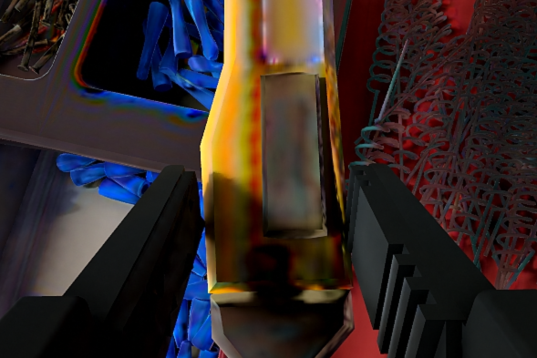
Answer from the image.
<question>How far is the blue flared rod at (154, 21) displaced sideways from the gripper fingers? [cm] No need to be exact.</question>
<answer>6 cm to the left</answer>
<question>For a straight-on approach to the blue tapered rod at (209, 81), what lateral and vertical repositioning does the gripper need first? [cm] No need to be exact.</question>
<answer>3 cm to the left / 0 cm up</answer>
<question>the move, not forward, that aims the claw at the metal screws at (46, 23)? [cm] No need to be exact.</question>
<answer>11 cm to the left / 3 cm up</answer>
